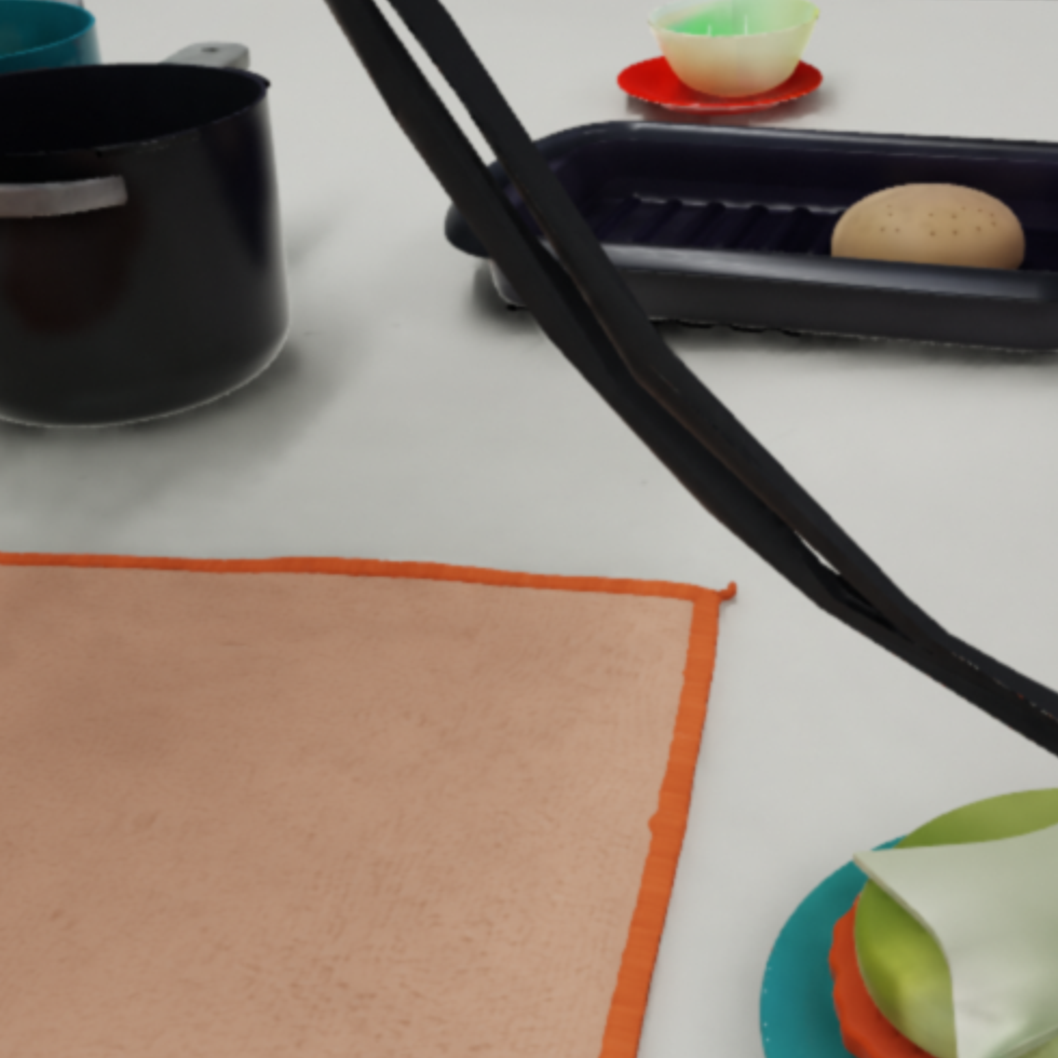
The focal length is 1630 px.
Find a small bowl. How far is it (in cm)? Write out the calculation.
Position in the image: (730, 42)
Endpoints: (658, 44), (807, 44)
Apparent size = 807 − 658 = 149 px
True size ≈ 7.0 cm
Depth = focal length × true size ÷ apparent size = 1630 × 7.0 ÷ 149 = 76.6 cm
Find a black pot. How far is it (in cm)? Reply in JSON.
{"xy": [173, 288], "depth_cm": 47.0}
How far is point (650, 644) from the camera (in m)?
0.379
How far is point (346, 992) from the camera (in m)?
0.288
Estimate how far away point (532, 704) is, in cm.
36.0
